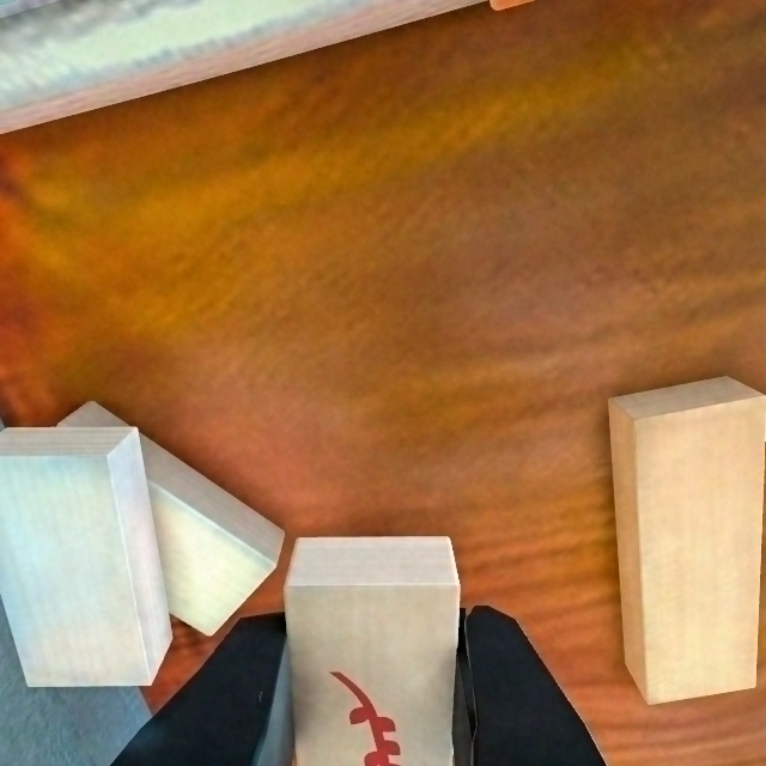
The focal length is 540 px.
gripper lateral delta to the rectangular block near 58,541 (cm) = 6.7 to the left
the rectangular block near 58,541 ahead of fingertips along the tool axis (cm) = 1.2
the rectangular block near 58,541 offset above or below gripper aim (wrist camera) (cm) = 1.4 up
